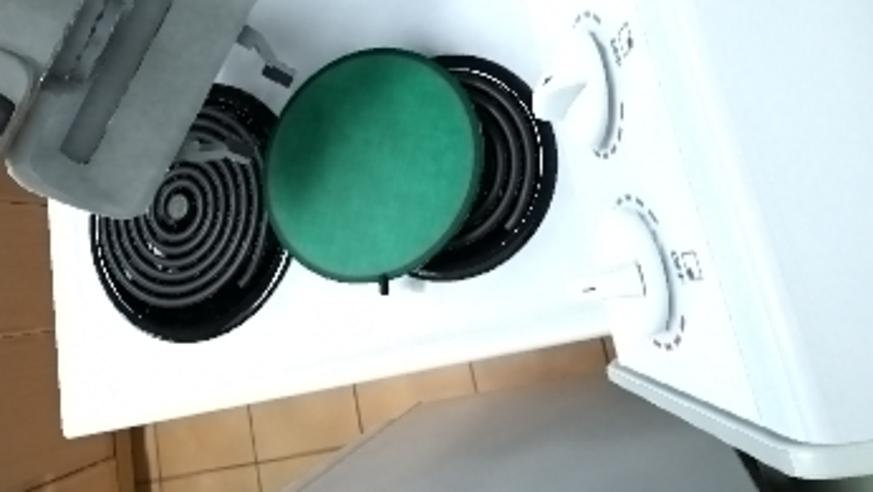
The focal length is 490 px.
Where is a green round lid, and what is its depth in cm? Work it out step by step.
Location: (404, 182)
Edge pixels: (288, 251), (458, 81)
Span in the image = sqrt((458 - 288)^2 + (251 - 81)^2) = 240 px
True span: about 19.7 cm
Distance from the camera = focal length * true span / span in the image = 490 * 19.7 / 240 = 40.2 cm
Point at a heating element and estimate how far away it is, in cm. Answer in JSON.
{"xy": [180, 210], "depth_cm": 45.7}
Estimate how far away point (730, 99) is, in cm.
12.3
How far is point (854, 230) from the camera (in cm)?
11.2
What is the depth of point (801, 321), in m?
0.113
